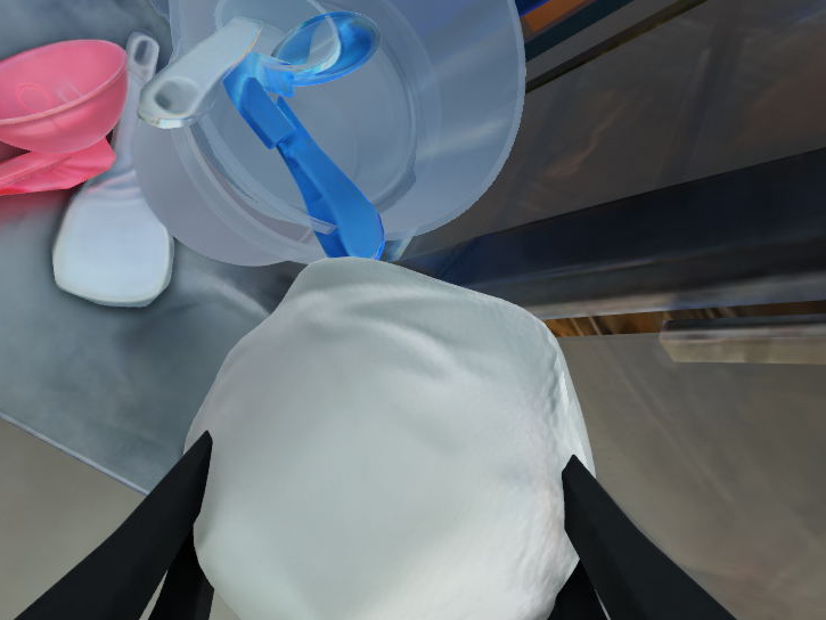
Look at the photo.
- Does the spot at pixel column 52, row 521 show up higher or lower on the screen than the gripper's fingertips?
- lower
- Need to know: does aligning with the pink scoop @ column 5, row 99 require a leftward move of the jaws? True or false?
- true
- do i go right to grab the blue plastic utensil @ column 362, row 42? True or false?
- false
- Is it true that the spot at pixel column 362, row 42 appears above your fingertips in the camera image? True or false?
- true
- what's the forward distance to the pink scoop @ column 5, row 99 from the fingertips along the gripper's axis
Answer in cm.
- approximately 27.0cm
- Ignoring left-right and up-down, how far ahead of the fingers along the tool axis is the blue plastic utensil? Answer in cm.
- approximately 25.2cm
